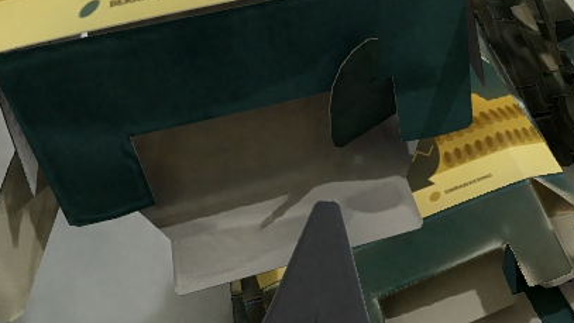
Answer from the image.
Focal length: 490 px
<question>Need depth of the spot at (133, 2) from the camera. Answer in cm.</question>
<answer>11.2 centimetres</answer>
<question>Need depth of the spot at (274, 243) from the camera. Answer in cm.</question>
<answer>12.9 centimetres</answer>
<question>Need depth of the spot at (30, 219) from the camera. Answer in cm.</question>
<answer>13.0 centimetres</answer>
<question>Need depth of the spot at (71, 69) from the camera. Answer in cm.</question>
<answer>11.2 centimetres</answer>
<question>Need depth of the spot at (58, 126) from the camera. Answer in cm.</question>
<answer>11.8 centimetres</answer>
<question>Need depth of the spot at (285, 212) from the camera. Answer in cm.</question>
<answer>13.3 centimetres</answer>
